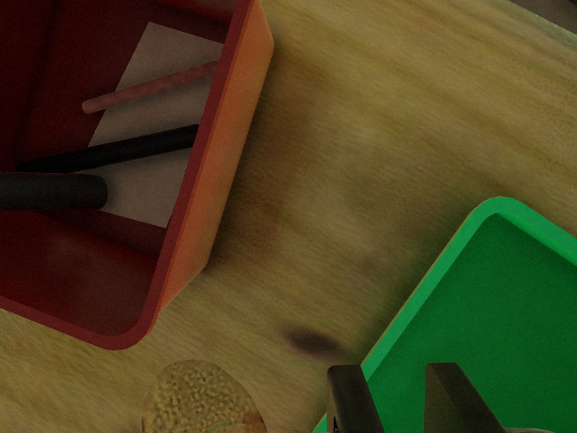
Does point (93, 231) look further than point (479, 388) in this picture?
Yes

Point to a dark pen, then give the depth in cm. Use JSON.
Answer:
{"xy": [132, 147], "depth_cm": 31.5}

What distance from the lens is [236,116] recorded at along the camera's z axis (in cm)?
27.3

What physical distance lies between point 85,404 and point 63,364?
0.022 meters

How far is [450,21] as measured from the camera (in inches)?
11.92

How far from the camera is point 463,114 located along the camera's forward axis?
0.996 feet

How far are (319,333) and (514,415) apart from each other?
0.087 metres

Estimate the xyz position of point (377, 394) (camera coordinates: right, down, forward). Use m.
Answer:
(0.038, 0.076, 0.312)

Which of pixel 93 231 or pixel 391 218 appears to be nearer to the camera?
pixel 391 218

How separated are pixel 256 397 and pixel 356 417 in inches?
7.73

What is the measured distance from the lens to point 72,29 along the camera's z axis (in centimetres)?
33.0

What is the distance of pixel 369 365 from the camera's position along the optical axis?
0.790ft

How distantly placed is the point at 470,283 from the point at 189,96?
0.145 m

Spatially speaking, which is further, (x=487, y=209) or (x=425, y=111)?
(x=425, y=111)

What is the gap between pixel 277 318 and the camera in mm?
322

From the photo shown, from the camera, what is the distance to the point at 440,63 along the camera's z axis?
0.304m

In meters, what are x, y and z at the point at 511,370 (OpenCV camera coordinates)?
(0.091, 0.063, 0.302)

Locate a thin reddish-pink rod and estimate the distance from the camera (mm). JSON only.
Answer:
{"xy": [166, 82], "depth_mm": 315}

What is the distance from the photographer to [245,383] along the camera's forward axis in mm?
327
